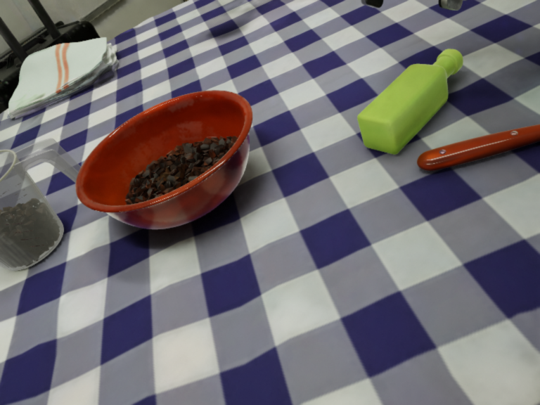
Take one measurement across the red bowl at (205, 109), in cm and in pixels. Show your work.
Physical size ≈ 14.4 cm
Edge pixels: (87, 206), (251, 124)
Apparent size = √((251 − 87)² + (206 − 124)²) = 183 px
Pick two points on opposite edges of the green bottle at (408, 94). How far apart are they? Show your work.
Physical size ≈ 4.4 cm
Edge pixels: (394, 80), (431, 118)
Apparent size = √((431 − 394)² + (118 − 80)²) = 53 px
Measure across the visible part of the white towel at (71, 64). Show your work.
Physical size ≈ 18.0 cm
Edge pixels: (13, 92), (111, 46)
Apparent size = √((111 − 13)² + (92 − 46)²) = 108 px
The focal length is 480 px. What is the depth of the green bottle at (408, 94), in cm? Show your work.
Distance from the camera = focal length × physical size / apparent size = 480 × 4.4 / 53 = 39.8 cm
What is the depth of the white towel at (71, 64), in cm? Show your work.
Distance from the camera = focal length × physical size / apparent size = 480 × 18.0 / 108 = 80.0 cm
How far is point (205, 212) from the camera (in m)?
0.39
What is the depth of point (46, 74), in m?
0.80
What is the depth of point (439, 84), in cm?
39.6
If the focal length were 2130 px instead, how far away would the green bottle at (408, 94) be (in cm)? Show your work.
Distance from the camera = focal length × physical size / apparent size = 2130 × 4.4 / 53 = 176.8 cm
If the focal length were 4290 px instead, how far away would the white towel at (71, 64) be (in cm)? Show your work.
Distance from the camera = focal length × physical size / apparent size = 4290 × 18.0 / 108 = 715.0 cm
